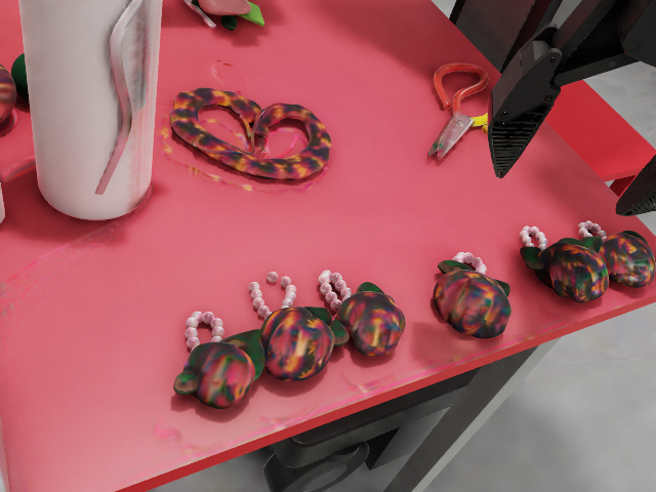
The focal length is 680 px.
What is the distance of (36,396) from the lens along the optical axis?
0.407 metres

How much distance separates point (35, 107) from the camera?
44.1cm

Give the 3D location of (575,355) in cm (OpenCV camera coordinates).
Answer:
(55.0, 24.3, 150.2)

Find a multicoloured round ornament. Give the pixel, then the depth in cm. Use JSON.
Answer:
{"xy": [207, 367], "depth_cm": 41.5}

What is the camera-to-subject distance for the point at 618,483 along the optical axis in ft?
4.306

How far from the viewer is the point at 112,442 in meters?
0.401

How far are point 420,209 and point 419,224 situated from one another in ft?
0.065

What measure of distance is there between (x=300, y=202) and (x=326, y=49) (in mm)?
243

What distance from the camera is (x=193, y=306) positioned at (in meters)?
0.477

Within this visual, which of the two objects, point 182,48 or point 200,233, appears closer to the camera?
point 200,233

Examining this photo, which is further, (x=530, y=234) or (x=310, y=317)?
(x=530, y=234)

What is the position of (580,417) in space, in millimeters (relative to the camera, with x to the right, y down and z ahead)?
(521, 354, 1393)

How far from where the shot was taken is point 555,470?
1295mm

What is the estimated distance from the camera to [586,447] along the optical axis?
1349 mm

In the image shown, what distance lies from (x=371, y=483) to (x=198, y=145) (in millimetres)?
820

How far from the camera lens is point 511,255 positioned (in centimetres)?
59.3

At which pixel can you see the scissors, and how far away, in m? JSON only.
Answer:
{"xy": [444, 139], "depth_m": 0.664}

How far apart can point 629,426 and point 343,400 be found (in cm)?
116.7

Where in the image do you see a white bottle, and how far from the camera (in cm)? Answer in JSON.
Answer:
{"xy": [105, 42], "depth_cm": 39.4}

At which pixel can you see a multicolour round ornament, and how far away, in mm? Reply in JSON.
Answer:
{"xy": [304, 356], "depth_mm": 438}
